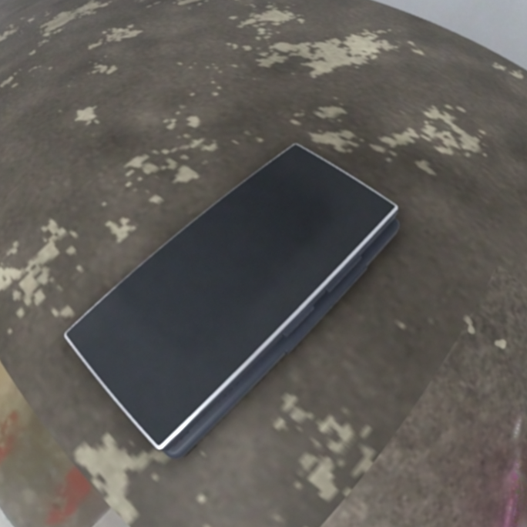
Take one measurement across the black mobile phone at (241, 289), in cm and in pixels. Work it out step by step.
Actual size ≈ 8.0 cm
Opposite edges: (183, 228), (294, 346)
Size in pixels = √((294 − 183)² + (346 − 228)²) = 162 px
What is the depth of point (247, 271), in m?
0.176
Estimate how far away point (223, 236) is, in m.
0.186
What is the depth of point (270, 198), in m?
0.195
